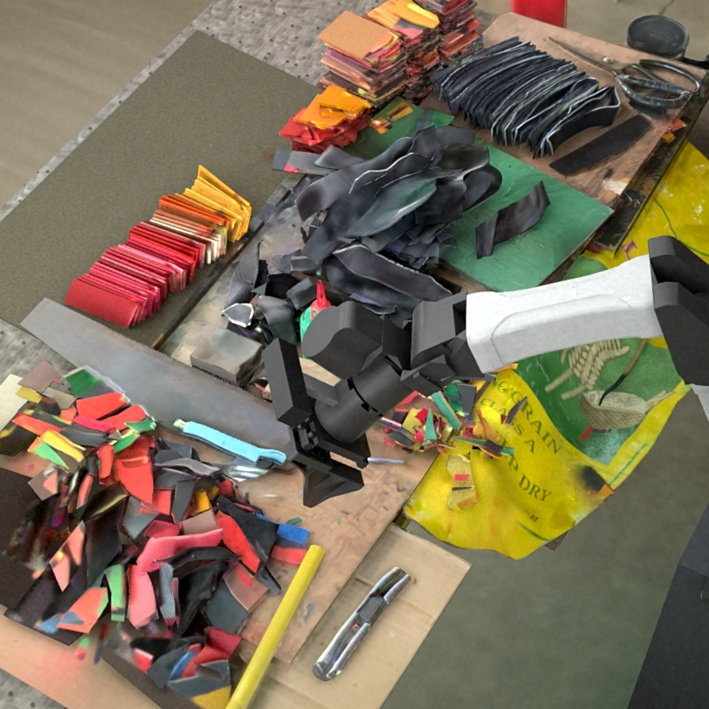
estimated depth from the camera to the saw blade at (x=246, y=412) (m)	1.87
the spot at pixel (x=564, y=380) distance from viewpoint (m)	2.00
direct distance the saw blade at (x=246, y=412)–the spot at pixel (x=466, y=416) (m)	0.26
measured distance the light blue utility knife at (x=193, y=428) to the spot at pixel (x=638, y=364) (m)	0.62
